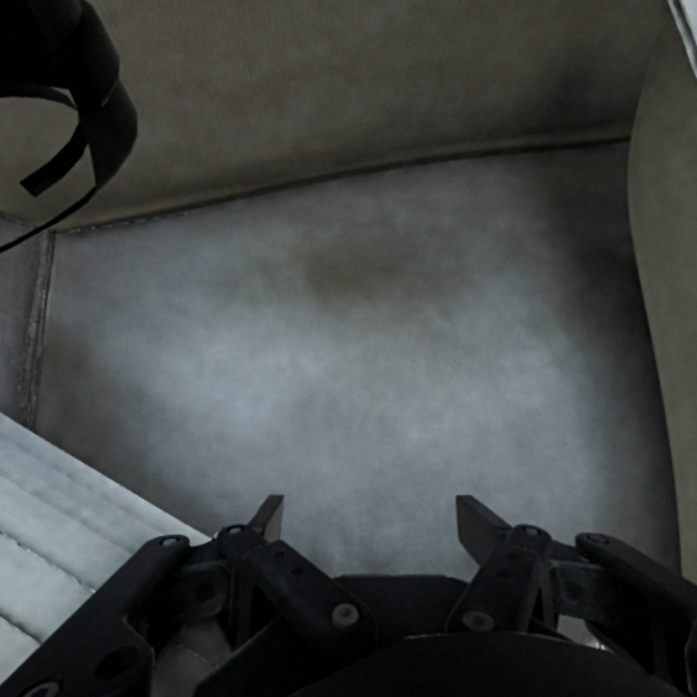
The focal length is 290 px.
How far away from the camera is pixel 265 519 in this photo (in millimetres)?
110

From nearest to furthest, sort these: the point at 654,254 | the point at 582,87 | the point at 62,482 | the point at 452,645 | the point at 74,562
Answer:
the point at 452,645 → the point at 74,562 → the point at 62,482 → the point at 654,254 → the point at 582,87

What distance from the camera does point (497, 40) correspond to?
0.595 ft

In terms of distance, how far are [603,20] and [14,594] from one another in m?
0.380

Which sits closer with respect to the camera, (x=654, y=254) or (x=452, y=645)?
(x=452, y=645)

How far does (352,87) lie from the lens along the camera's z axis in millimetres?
187

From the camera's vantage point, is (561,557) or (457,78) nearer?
(561,557)

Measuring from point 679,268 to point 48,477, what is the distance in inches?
11.58

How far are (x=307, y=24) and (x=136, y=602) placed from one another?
25.2 cm

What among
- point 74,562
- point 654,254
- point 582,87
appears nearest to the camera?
point 74,562

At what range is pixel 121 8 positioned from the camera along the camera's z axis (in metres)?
0.138

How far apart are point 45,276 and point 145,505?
28.3 centimetres

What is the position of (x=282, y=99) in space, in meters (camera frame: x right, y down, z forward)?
(-0.044, -0.157, 0.185)

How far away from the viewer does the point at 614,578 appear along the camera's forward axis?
3.43 inches

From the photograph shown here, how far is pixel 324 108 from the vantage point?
0.639ft

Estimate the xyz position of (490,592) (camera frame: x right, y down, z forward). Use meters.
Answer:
(0.030, 0.053, 0.065)

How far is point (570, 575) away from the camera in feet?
0.295

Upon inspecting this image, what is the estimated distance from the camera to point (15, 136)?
0.175 m

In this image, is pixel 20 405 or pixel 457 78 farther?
pixel 20 405

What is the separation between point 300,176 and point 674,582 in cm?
29.2

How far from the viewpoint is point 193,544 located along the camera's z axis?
0.116m

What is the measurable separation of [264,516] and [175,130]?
0.776 feet

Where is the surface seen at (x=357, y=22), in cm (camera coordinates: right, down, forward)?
(0.3, -17.7, 16.2)
